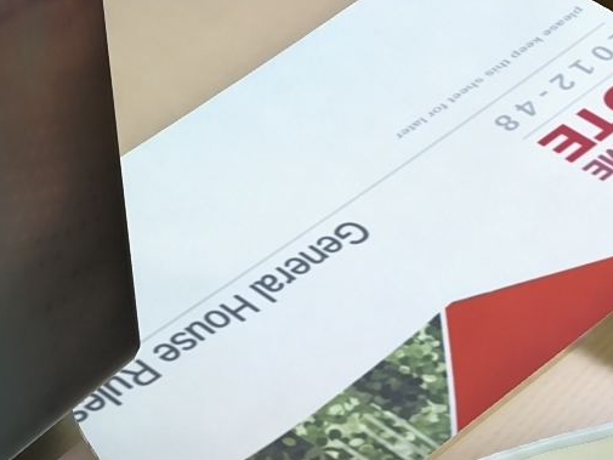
**Estimate the camera's range to pixel (94, 223). Measure in centimetres.**
28.7cm

**What is the distance between the camera and pixel (584, 193) (centimetres)?**
47.7cm

**how far pixel (329, 365) from pixel (94, 223)
Measure in centimetres.**
16.2cm

**I'd like the distance from the camera to pixel (429, 101). Measure in centimetres.**
49.6cm

**How far would I have to move to get from pixel (429, 101) to pixel (584, 193) in a straight line (centimetres)?**
3.7cm

**In this picture, how far from the camera is pixel (539, 126) (centimetres)?**
49.0cm

